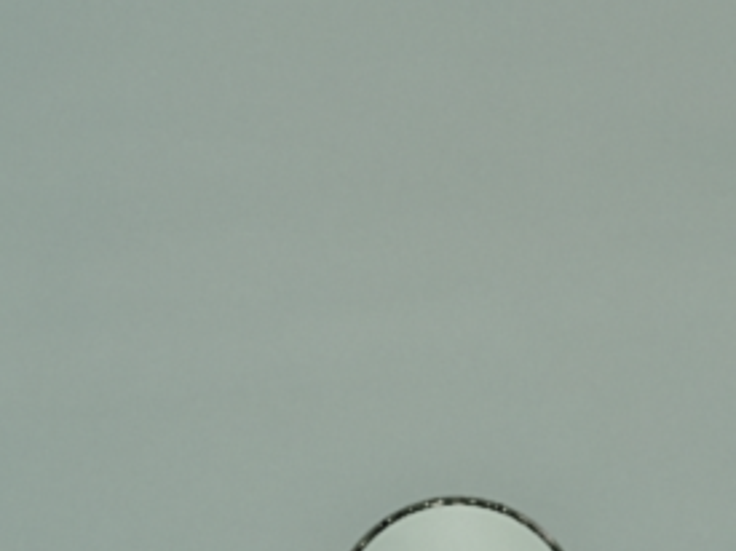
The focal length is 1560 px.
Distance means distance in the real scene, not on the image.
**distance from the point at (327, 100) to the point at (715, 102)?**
As the crow flies, the point at (327, 100) to the point at (715, 102) is 4.1 cm.

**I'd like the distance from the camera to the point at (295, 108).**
From the viewpoint of this photo, the point at (295, 108) is 16.4 cm away.

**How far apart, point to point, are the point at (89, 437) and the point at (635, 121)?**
Going straight from the point at (89, 437) to the point at (635, 121) covers 6.4 cm.

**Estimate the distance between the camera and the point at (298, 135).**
The distance from the camera to the point at (298, 135) comes out to 16.3 cm.

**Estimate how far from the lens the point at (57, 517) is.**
The z-distance from the camera to the point at (57, 517) is 15.2 cm.

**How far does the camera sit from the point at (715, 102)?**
The point at (715, 102) has a depth from the camera of 16.2 cm.

